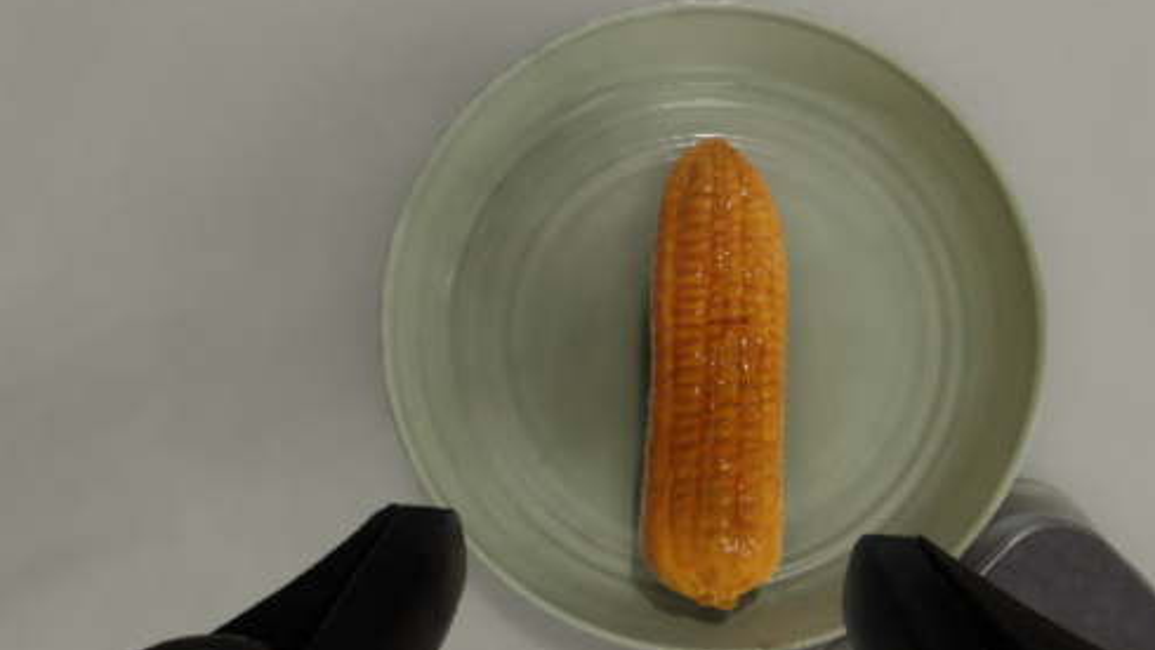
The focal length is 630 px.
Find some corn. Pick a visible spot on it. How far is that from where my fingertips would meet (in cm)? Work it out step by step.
Where the fingertips would meet: pixel (657, 566), depth ≈ 12.0 cm
Corn: pixel (713, 556), depth ≈ 16.2 cm
Forward = object depth − fingertip depth = 16.2 − 12.0 = 4.2 cm
Right of the fingertips ≈ 1.4 cm
Down from the fingertips ≈ 0.8 cm
Straight-line distance = √(forward² + right² + down²) = √(4.2² + 1.4² + 0.8²) = 4.5 cm
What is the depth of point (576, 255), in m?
0.21
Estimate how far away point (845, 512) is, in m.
0.20
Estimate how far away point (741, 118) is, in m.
0.21
